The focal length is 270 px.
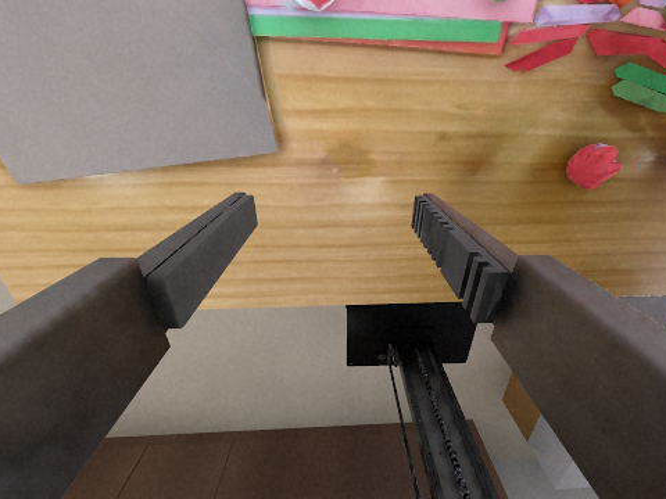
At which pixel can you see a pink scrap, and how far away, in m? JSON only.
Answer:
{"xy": [644, 17], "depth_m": 0.271}

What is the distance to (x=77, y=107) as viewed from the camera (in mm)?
328

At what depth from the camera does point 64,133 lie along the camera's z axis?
0.341 metres

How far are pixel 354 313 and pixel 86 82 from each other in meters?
0.853

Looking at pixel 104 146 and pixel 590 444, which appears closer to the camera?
pixel 590 444

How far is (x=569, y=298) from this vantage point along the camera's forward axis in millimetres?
33

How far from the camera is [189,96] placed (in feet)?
1.041

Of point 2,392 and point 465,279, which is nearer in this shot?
point 2,392

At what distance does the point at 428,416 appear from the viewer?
754mm

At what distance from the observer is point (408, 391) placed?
0.801 m

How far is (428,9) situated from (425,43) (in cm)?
2.9

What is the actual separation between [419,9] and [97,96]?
36.3cm

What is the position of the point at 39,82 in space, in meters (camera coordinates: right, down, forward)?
(-0.311, -0.180, 0.319)

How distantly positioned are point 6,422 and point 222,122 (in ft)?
1.160

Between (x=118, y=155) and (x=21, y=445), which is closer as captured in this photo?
(x=21, y=445)

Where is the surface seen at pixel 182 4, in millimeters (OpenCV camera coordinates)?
(-145, -245, 282)

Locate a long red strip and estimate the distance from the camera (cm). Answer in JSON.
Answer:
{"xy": [662, 50], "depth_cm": 28.1}

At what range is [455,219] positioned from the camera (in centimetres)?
7.0

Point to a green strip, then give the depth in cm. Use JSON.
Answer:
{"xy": [652, 78], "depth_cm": 29.4}

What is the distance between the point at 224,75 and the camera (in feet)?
1.006
